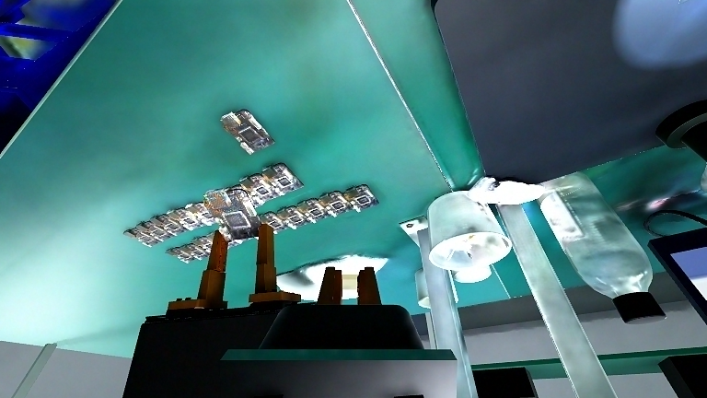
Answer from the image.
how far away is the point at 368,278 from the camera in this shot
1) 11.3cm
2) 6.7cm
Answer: 1
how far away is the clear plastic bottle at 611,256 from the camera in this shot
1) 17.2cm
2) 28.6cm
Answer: 2
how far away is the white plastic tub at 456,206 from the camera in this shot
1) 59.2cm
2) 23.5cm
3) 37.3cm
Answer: 3
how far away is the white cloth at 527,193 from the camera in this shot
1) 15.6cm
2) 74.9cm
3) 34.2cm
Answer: 3
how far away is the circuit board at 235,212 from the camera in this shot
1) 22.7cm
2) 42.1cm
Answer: 1
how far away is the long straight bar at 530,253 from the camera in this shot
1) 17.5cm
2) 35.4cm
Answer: 2
